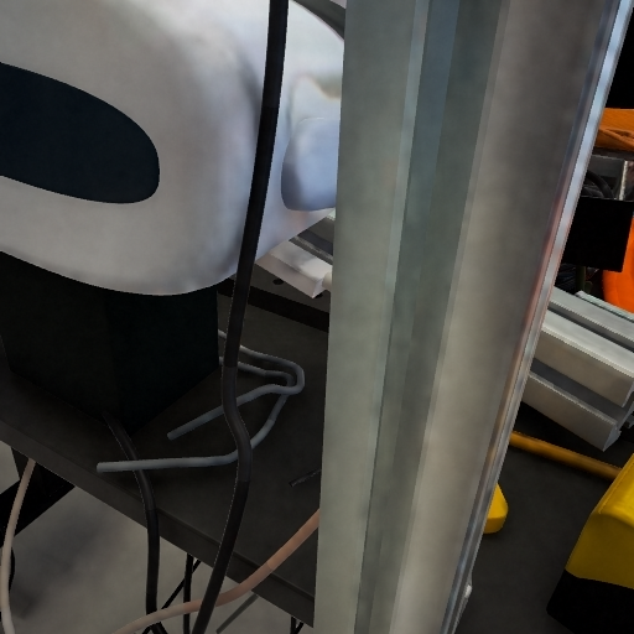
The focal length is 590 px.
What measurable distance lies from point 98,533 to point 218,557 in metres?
0.94

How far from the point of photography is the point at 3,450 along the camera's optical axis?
1137 millimetres

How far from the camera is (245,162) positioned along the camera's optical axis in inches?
5.65

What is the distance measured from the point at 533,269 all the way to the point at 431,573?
0.06 m

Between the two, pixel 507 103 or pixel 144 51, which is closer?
pixel 507 103

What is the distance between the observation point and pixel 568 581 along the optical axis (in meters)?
0.18

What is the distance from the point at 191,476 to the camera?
0.23m

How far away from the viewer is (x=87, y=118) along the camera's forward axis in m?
0.15

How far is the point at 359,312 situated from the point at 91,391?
0.18 metres

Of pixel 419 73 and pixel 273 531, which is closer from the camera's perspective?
pixel 419 73

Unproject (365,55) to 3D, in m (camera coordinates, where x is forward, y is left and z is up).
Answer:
(0.070, -0.006, 0.031)

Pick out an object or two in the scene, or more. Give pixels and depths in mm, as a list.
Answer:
- orange rod [603,469]: 240 mm

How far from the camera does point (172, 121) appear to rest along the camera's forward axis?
0.14 m

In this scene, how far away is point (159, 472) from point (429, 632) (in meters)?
0.14

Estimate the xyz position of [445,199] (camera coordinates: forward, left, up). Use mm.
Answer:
(82, -18, 16)

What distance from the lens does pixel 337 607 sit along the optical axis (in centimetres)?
12.9

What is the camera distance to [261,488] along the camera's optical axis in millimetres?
228

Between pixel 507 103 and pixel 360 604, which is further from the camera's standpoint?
pixel 360 604
